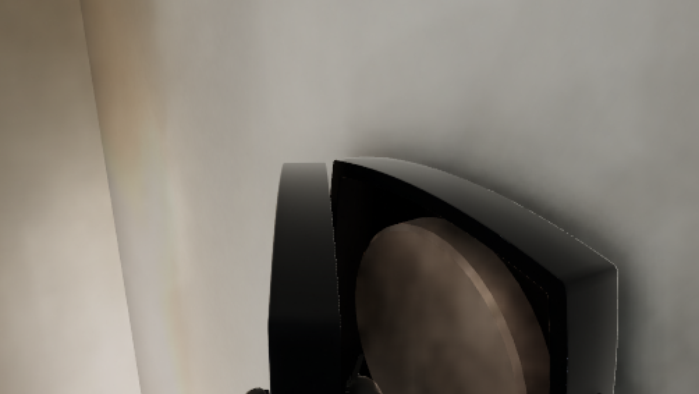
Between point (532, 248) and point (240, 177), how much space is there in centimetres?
12.7

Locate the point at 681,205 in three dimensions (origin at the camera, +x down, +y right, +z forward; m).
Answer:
(0.001, 0.046, 0.093)

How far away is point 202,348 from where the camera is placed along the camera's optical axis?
277 mm

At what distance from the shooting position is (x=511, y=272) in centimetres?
11.0

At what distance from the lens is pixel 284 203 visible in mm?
106

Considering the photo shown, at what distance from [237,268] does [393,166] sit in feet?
0.375

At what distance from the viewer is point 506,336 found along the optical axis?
0.104m

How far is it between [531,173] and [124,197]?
253 mm

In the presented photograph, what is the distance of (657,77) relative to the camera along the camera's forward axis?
0.091 metres

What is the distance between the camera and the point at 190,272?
0.267 metres

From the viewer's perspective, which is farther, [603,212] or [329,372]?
[603,212]

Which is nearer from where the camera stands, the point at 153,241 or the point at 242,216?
the point at 242,216

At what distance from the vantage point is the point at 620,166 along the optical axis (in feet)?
0.325

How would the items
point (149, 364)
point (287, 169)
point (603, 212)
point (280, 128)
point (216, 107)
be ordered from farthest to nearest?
point (149, 364), point (216, 107), point (280, 128), point (287, 169), point (603, 212)

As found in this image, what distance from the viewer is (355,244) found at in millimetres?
145

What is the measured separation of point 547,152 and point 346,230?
0.050 meters

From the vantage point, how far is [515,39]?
0.108 metres

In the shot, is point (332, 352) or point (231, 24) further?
point (231, 24)

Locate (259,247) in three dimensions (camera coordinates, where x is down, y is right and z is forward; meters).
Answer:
(0.016, -0.029, 0.207)

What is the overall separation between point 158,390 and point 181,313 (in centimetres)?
9.2

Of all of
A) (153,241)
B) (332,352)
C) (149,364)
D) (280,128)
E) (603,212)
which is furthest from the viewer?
(149,364)

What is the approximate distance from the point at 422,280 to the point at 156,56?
0.536 feet

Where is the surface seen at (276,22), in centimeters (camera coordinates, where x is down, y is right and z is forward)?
(-4.5, -1.9, 16.7)
